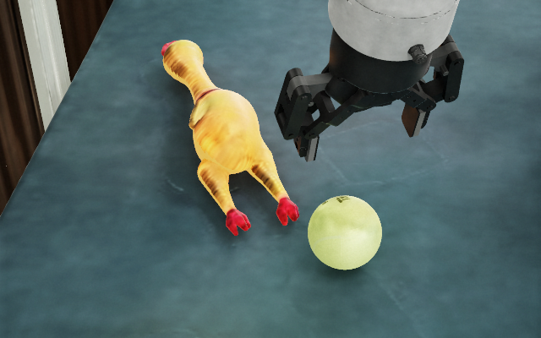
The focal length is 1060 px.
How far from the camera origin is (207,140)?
3.449 ft

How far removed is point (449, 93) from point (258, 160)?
0.268 metres

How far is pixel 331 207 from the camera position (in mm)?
938

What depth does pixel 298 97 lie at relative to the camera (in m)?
0.784

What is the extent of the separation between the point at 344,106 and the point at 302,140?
2.19 inches

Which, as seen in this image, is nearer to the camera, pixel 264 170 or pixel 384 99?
pixel 384 99

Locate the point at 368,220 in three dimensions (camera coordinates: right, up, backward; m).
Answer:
(0.086, -0.046, -0.933)

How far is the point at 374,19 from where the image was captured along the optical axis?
0.698 meters

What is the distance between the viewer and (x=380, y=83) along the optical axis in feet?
2.495

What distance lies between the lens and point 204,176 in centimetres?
105.5

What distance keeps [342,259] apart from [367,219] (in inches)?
1.64

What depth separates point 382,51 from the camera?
720 mm

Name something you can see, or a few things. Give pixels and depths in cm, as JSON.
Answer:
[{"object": "yellow rubber chicken", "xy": [236, 129], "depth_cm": 104.9}, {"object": "yellow tennis ball", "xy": [353, 237], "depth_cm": 92.5}]

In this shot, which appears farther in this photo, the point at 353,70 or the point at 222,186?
the point at 222,186

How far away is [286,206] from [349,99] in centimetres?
23.1

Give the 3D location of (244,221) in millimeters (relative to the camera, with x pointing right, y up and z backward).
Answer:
(-24, -50, -1005)

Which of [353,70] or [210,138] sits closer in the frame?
[353,70]

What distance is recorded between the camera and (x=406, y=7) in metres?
0.683
